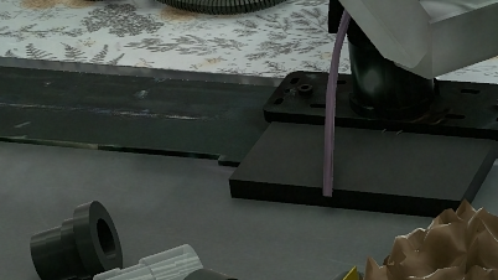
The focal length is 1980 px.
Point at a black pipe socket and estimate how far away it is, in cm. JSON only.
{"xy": [91, 238], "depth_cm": 138.0}
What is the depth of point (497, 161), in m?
1.486
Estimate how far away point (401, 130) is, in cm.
151.1
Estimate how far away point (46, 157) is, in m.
1.592
